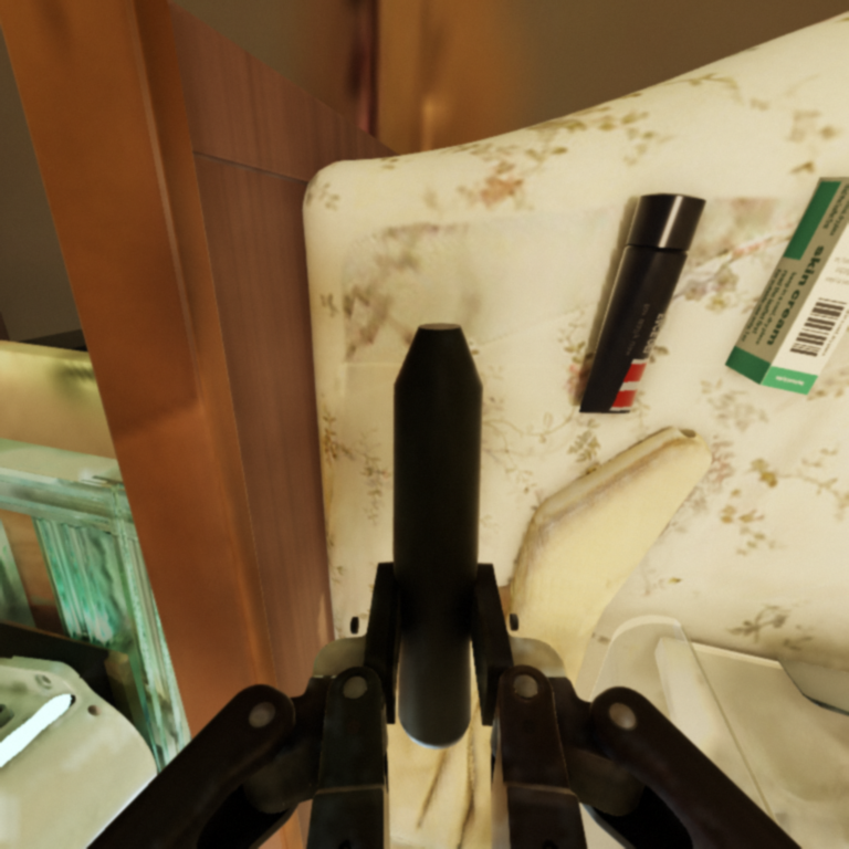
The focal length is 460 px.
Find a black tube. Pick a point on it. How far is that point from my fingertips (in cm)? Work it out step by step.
Where the fingertips would meet: pixel (435, 588), depth ≈ 14.4 cm
Black tube: pixel (638, 274), depth ≈ 24.6 cm
Ahead = object depth - fingertip depth = 24.6 - 14.4 = 10.2 cm
Right of the fingertips ≈ 11.1 cm
Down from the fingertips ≈ -13.1 cm
Straight-line distance = sqrt(ahead^2 + right^2 + down^2) = sqrt(10.2^2 + 11.1^2 + (-13.1)^2) = 20.0 cm
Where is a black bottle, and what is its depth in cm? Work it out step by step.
Position in the image: (440, 600)
Opposite edges: (392, 535), (478, 536)
Span in pixels = sqrt((478 - 392)^2 + (536 - 535)^2) = 86 px
Real span ≈ 2.3 cm
Depth = focal length * real span / span in pixels = 460 * 2.3 / 86 = 12.3 cm
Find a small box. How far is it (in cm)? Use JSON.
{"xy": [782, 335], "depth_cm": 24.3}
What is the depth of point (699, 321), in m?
0.275
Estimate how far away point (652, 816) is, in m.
0.095
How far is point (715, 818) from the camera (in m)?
0.076
